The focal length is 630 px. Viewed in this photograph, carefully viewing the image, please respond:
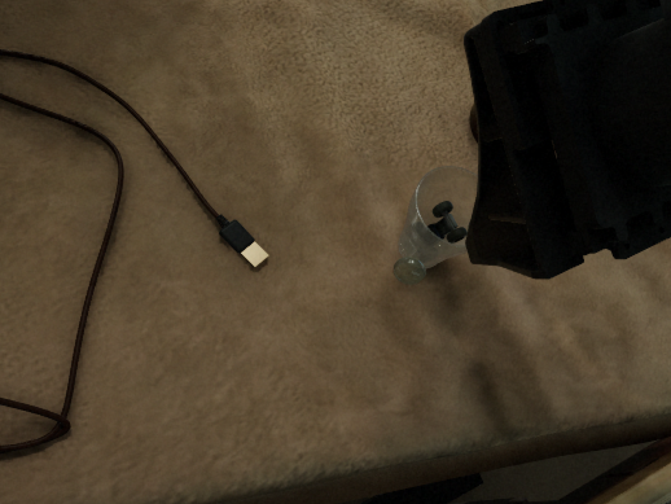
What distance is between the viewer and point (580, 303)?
0.43 metres

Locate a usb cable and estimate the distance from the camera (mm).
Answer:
[231,232], 375 mm

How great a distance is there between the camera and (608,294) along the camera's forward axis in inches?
17.38

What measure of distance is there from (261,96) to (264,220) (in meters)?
0.09

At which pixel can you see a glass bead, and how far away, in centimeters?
[413, 266], 38.5 centimeters

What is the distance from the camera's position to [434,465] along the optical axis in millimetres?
416

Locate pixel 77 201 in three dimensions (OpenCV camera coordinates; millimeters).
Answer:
(-148, -29, 364)

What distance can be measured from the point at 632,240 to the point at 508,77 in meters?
0.08

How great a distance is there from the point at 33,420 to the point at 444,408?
0.739ft

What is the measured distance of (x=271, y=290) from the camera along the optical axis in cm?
37.6

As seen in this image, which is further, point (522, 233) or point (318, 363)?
point (318, 363)

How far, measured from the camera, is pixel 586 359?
0.42m

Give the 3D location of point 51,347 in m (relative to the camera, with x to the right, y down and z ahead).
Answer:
(-0.148, 0.050, 0.329)

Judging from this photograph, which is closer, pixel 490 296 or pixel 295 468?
pixel 295 468

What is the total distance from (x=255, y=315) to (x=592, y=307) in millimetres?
233

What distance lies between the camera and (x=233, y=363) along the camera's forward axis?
0.35 m

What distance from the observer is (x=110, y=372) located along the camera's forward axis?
1.092 ft

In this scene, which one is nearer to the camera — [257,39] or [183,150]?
[183,150]

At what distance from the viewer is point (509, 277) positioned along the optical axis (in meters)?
0.42
